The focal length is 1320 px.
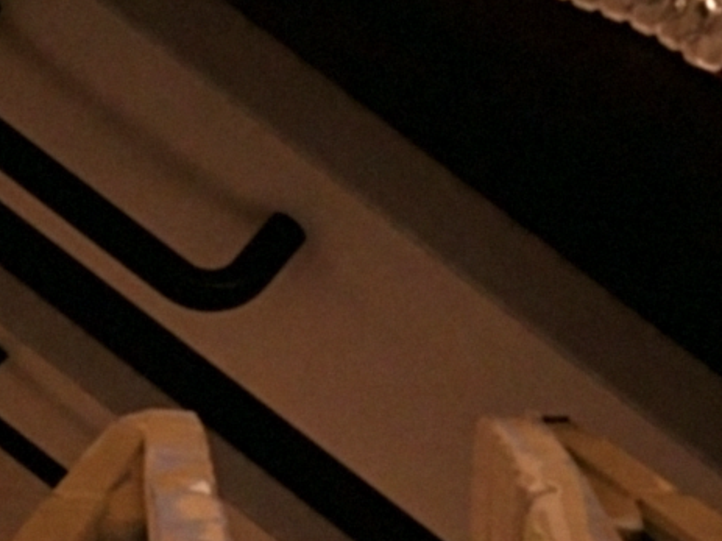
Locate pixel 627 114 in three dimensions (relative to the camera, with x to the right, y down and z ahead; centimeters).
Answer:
(8.6, -5.0, 43.3)

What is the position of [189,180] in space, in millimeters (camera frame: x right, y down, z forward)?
(-39, -20, 299)

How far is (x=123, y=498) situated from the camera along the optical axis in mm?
143

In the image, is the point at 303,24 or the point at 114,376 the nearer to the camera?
the point at 303,24

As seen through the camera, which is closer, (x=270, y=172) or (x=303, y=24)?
(x=270, y=172)

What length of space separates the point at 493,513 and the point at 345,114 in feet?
0.402

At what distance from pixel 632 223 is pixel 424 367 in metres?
0.144

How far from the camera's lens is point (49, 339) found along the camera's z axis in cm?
48.4

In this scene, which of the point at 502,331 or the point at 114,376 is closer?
the point at 502,331

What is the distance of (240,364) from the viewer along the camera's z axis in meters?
0.365

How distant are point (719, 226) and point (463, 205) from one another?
0.604 ft

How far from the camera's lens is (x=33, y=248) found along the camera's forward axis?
24.52 inches

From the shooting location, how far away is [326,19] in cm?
42.0

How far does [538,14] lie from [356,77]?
0.069m

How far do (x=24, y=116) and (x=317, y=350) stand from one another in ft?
0.306

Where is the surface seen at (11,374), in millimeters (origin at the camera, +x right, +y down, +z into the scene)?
(-141, 42, 527)

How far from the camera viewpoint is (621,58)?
44.1 cm

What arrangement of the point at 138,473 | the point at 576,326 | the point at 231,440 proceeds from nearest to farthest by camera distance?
the point at 138,473
the point at 576,326
the point at 231,440

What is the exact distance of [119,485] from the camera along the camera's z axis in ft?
0.482

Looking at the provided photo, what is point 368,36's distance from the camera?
421 millimetres

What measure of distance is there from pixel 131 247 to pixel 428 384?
7.7cm

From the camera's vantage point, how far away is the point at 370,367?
0.316 m

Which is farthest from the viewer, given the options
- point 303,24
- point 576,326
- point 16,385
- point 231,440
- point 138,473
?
point 231,440
